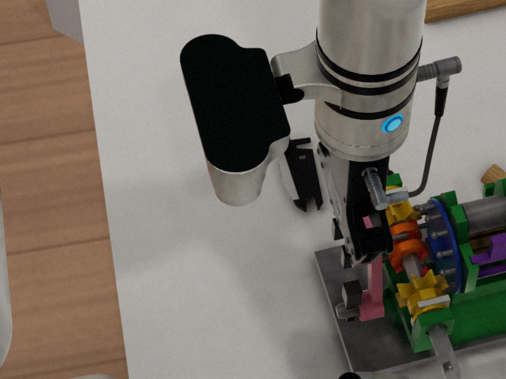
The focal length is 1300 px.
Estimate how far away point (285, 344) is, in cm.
99.6
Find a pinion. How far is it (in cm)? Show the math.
Position in the image: (434, 289)
Opposite edges: (399, 306), (446, 281)
Apparent span = √((446 − 399)² + (306 − 281)²) = 53 px
Actual span ≈ 3.7 cm
Depth = focal length × actual span ÷ apparent span = 1300 × 3.7 ÷ 53 = 90.8 cm
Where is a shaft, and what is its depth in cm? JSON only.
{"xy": [447, 353], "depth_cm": 87.5}
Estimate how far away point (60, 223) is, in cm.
192.5
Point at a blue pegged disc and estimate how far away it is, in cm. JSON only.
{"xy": [442, 252], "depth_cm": 89.4}
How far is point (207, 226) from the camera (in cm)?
105.6
